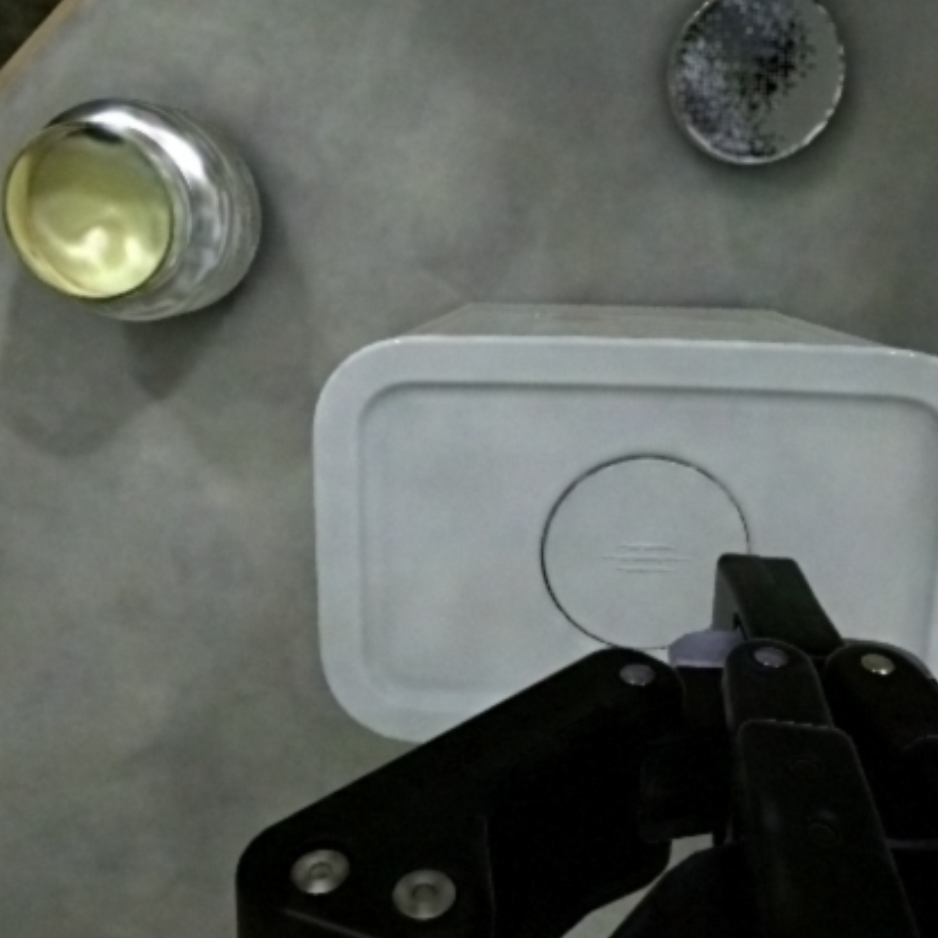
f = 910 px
Q: the candle jar at column 102, row 195 less than 7.6 inches from the end effector fingertips
A: no
Q: fingertips to the round silver lid at column 733, row 68 under 4 inches?
A: no
